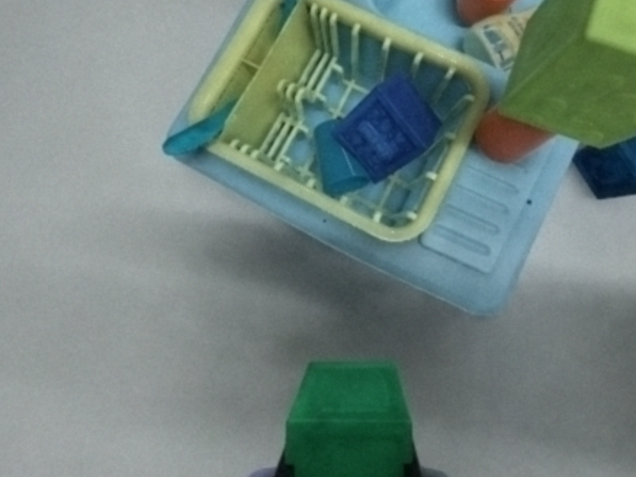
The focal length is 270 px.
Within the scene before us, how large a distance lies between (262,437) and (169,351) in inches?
4.88

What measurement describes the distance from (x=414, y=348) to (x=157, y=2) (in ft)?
1.553

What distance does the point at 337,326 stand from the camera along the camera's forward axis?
0.284 meters

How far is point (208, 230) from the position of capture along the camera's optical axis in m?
0.307

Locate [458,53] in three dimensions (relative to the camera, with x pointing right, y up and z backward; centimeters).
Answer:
(10.4, 13.5, -16.6)

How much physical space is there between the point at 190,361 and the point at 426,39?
354 mm

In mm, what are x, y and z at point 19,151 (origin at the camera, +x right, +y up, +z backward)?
(-311, 99, -343)

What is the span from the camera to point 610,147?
192mm

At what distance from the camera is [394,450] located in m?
0.121

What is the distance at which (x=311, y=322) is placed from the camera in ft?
0.948

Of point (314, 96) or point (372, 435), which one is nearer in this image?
point (372, 435)

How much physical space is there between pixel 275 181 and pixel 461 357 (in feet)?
0.802

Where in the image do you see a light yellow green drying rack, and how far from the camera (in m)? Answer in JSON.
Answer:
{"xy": [296, 53], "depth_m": 0.206}

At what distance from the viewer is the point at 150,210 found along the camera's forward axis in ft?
1.043

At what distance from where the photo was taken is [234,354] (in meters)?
0.304

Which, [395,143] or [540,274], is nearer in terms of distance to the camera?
[395,143]

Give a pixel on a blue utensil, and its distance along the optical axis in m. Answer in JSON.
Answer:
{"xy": [186, 144], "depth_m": 0.175}

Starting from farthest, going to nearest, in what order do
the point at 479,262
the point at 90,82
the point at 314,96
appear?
the point at 90,82, the point at 314,96, the point at 479,262

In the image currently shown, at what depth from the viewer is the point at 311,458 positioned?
0.418 ft
